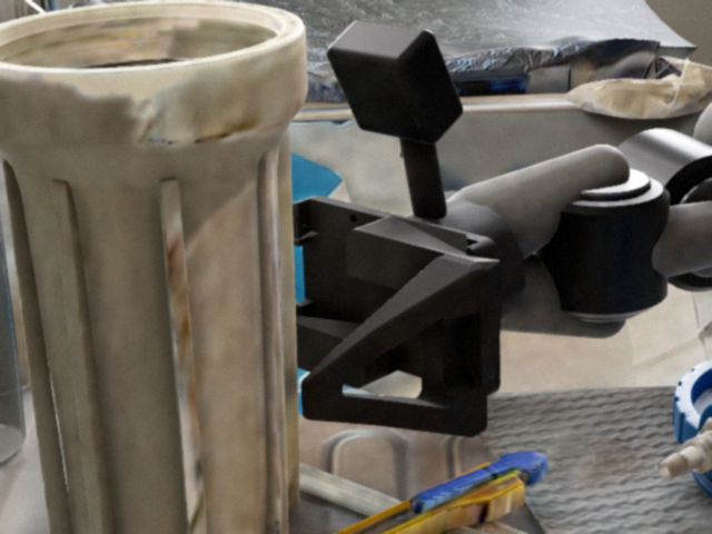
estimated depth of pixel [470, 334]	0.607 m.
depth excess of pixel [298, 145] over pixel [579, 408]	0.475 m.
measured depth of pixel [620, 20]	1.441 m.
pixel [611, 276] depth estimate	0.694 m.
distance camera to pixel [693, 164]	0.724 m.
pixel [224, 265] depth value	0.534 m.
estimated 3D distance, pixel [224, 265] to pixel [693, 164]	0.272 m.
